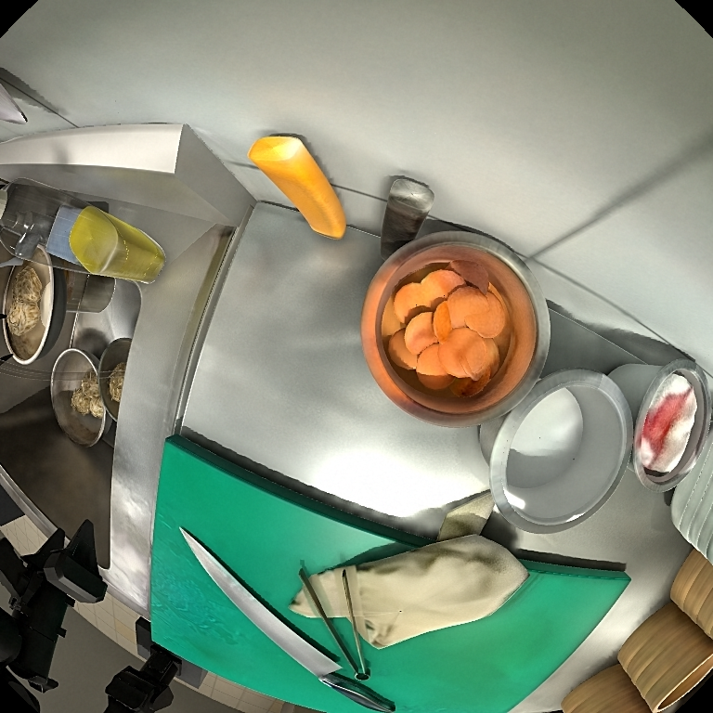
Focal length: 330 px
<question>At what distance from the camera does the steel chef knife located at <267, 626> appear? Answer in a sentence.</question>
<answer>The steel chef knife located at <267, 626> lies at roughly 275mm from the camera.</answer>
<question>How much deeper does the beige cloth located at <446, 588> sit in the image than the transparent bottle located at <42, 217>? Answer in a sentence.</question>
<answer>The range offset of the beige cloth located at <446, 588> beyond the transparent bottle located at <42, 217> is 103mm.</answer>
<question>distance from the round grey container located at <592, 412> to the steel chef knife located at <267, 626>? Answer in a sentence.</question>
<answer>The segment joining the round grey container located at <592, 412> and the steel chef knife located at <267, 626> has a length of 385mm.</answer>
